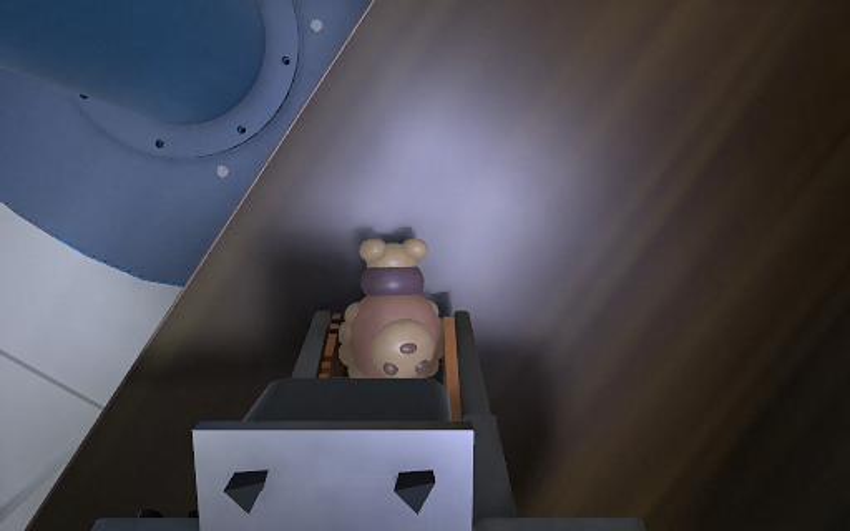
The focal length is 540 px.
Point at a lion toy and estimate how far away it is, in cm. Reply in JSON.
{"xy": [379, 334], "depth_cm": 13.3}
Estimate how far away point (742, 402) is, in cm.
18.2
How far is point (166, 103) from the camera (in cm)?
46.6
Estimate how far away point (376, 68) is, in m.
0.153
